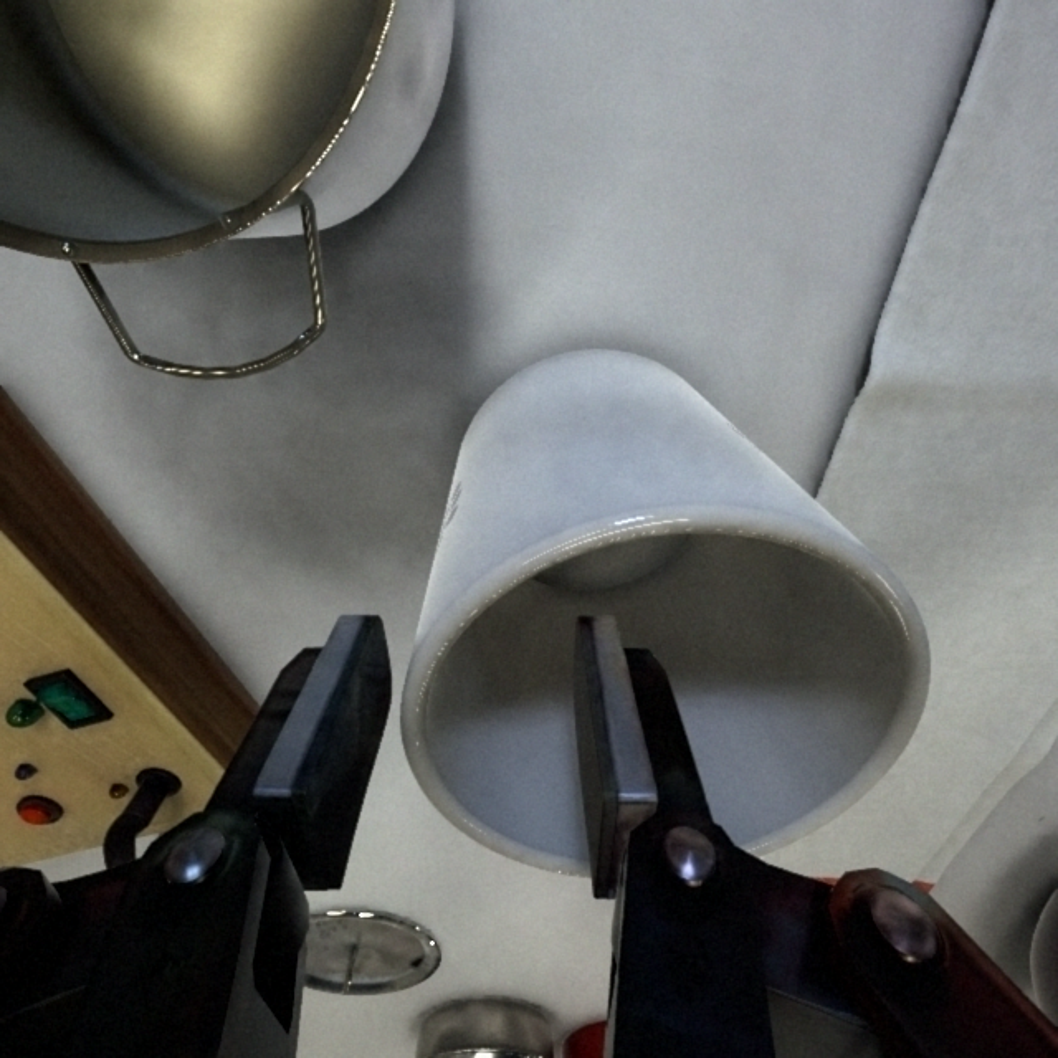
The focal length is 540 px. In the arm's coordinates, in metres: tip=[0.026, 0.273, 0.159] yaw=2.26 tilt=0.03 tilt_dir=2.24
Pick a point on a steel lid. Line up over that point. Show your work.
Steel lid: at (389, 961)
Going straight down, the gripper lands at: (493, 488)
Error right in the image ≈ -0.071 m
Error up in the image ≈ -0.303 m
Image right, in the arm's axes = (cos(yaw), sin(yaw)) = (cos(2.26), sin(2.26)) = (-0.636, 0.772)
Image up, in the arm's axes = (-sin(yaw), cos(yaw)) = (-0.772, -0.636)
Move = error right × image right + error up × image up = -0.071 × (-0.636, 0.772) + (-0.303) × (-0.772, -0.636) = (0.279, 0.138) m
Target = tip + move = (0.026, 0.273) + (0.279, 0.138) = (0.305, 0.411) m
Distance to move = √(0.279² + 0.138²) = 0.311 m
Lined up before the move (within 0.02 m)? 0.311 ≥ 0.02, so no
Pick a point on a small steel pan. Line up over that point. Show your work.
Small steel pan: at (440, 1037)
Going straight down, the gripper lands at: (493, 488)
Error right in the image ≈ -0.045 m
Error up in the image ≈ -0.368 m
Image right, in the arm's axes = (cos(yaw), sin(yaw)) = (cos(2.26), sin(2.26)) = (-0.636, 0.772)
Image up, in the arm's axes = (-sin(yaw), cos(yaw)) = (-0.772, -0.636)
Move = error right × image right + error up × image up = -0.045 × (-0.636, 0.772) + (-0.368) × (-0.772, -0.636) = (0.313, 0.199) m
Target = tip + move = (0.026, 0.273) + (0.313, 0.199) = (0.339, 0.472) m
Distance to move = √(0.313² + 0.199²) = 0.371 m
Lined up before the move (within 0.02 m)? 0.371 ≥ 0.02, so no
